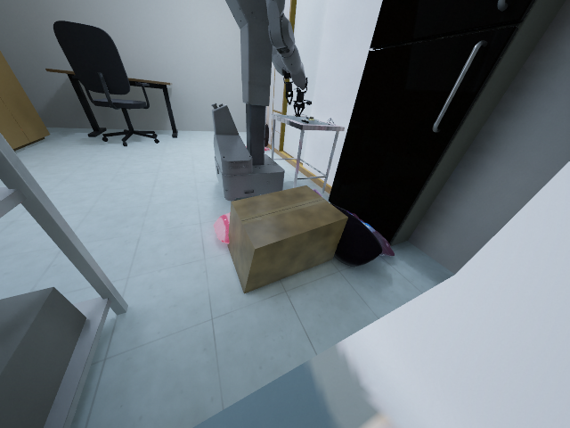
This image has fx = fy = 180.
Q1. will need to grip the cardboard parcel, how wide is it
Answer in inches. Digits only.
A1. 23.9

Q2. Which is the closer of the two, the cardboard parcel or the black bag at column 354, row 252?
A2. cardboard parcel

